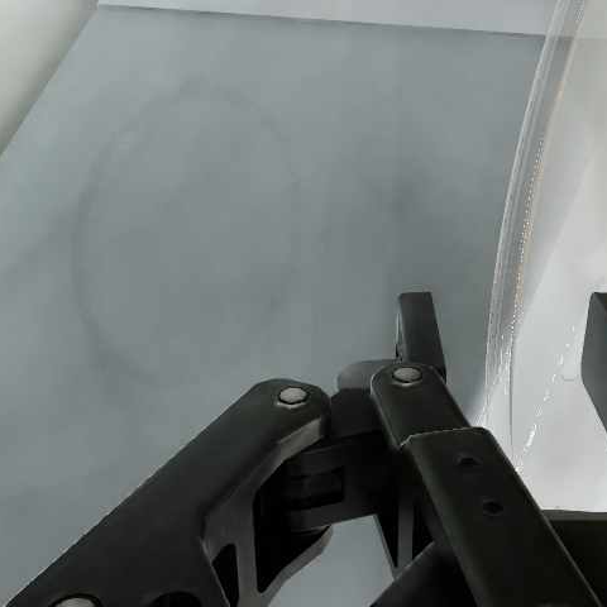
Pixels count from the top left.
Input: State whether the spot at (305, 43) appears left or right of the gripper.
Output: left
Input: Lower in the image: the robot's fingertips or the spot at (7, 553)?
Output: the spot at (7, 553)
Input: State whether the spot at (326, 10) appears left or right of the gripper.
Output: left
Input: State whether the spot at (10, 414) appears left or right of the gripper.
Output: left
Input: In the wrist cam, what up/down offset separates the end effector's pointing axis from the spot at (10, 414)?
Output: down by 6.2 cm
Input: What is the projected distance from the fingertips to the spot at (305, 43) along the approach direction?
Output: 13.9 cm
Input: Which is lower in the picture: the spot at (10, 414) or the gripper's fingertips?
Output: the spot at (10, 414)
